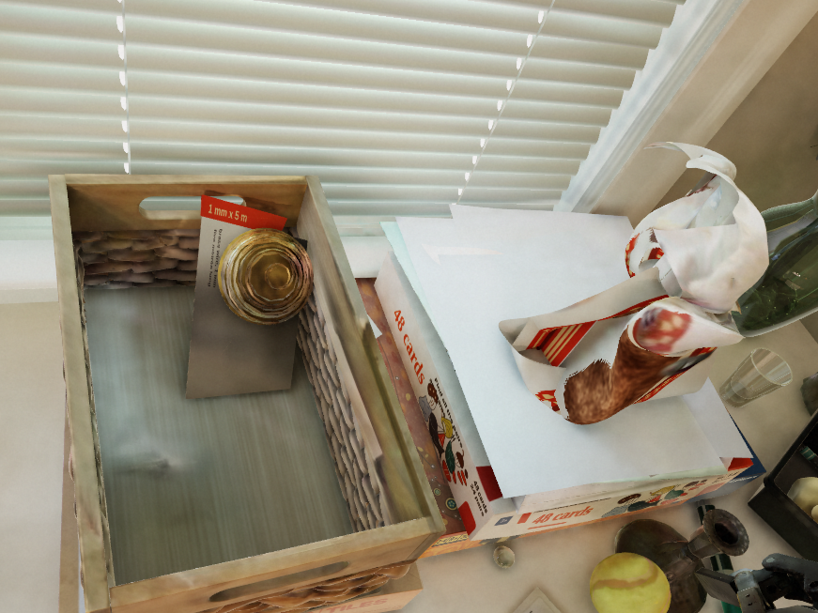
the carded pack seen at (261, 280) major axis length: 14.1 centimetres
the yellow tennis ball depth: 52.6 centimetres
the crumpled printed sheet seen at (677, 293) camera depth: 42.5 centimetres
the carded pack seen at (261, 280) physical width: 8.5 centimetres
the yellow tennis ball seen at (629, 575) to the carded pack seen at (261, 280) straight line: 37.9 centimetres
